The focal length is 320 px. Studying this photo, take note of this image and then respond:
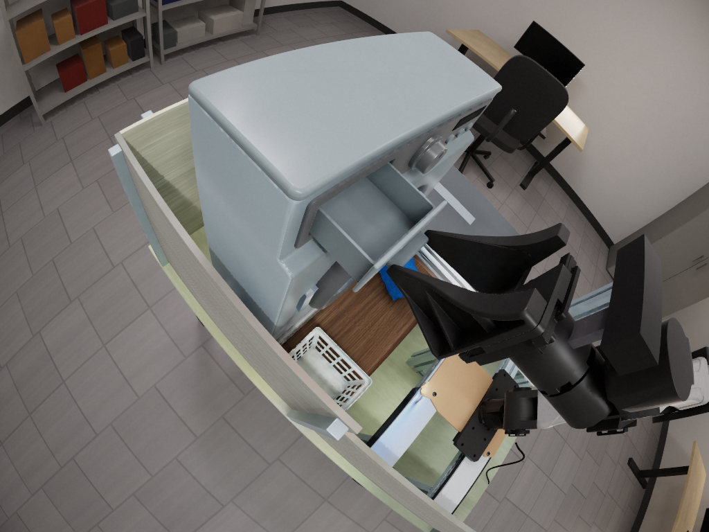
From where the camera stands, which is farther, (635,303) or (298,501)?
(298,501)

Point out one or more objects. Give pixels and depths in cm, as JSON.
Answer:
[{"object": "washing machine dial", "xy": [432, 147], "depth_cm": 30.3}, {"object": "white basket", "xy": [311, 365], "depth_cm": 60.7}]

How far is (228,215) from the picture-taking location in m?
0.288

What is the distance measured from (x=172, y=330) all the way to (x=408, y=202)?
4.586 ft

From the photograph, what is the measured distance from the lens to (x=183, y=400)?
1.189 metres

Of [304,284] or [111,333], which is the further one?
[111,333]

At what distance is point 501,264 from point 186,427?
1435 mm

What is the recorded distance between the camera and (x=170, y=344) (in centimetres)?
126.8

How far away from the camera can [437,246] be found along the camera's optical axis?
268mm

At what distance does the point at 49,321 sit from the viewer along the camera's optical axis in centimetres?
106.3

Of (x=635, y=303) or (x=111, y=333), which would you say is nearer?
(x=635, y=303)

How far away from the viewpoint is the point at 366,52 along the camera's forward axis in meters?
0.286

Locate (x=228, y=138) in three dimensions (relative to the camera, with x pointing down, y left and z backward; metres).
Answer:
(-0.089, 0.088, -0.199)

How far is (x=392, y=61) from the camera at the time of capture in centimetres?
29.3

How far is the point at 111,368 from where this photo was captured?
3.674ft

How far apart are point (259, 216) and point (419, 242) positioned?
132mm

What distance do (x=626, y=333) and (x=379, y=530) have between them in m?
1.651

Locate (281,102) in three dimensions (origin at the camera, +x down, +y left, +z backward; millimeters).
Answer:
(-123, 55, -214)
